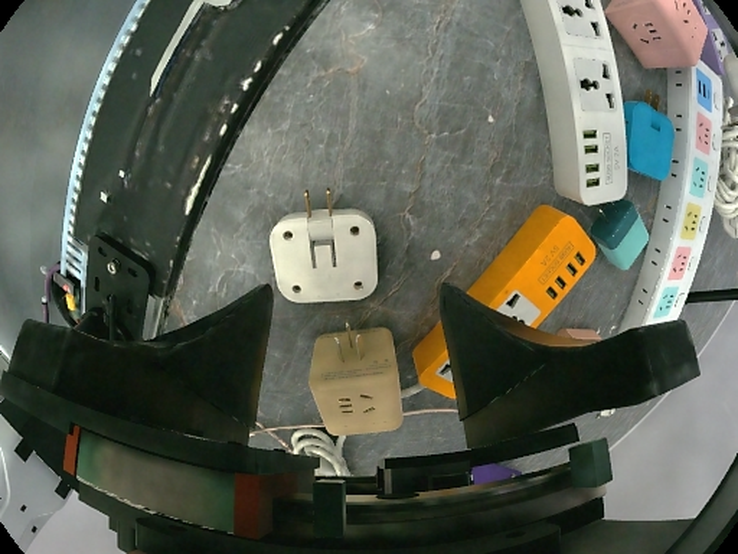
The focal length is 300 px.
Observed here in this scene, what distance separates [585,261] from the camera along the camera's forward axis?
176 millimetres

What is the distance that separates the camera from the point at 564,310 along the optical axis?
23.0 cm

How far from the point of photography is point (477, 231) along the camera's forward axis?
0.20 metres

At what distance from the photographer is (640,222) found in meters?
0.17

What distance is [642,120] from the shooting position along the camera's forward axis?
142 millimetres

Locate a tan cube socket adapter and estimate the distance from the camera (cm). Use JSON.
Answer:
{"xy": [365, 394], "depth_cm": 17.9}

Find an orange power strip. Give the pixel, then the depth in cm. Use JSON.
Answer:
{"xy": [529, 296], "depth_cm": 18.5}

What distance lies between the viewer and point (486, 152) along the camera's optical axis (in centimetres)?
17.3

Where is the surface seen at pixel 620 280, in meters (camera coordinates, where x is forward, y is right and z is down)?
(0.220, 0.239, 0.003)

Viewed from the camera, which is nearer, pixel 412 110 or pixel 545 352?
pixel 545 352

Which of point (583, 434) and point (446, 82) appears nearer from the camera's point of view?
point (446, 82)

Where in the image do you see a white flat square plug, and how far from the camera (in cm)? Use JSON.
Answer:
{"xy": [338, 270], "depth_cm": 18.8}

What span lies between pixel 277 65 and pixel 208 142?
0.07 m

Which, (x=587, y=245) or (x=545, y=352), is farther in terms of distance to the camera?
(x=587, y=245)

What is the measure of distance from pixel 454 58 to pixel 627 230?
0.17 metres

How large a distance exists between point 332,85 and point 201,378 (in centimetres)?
16.4

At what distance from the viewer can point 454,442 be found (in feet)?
0.99

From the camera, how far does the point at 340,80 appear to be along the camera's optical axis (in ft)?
0.50

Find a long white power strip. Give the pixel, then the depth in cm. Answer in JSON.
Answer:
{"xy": [688, 189], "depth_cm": 15.0}

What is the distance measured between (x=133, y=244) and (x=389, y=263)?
197 millimetres

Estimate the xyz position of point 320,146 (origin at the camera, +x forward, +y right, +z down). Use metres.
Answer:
(0.170, -0.029, -0.078)

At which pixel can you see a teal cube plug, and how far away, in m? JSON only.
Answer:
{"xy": [610, 228], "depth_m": 0.176}
